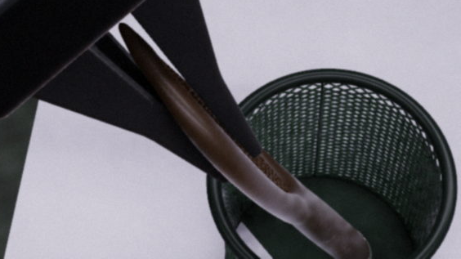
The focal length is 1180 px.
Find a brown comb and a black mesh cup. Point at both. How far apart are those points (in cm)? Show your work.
Brown comb: at (270, 184), depth ~ 32.6 cm
Black mesh cup: at (396, 230), depth ~ 51.7 cm
Offset across the image ~ 7.4 cm
Depth offset = 51.7 - 32.6 = 19.1 cm
Total distance = sqrt(offset across the image**2 + depth offset**2) = sqrt(7.4**2 + 19.1**2) = 20.5 cm
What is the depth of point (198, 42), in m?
0.298
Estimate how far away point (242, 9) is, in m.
0.571
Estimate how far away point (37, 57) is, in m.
0.208
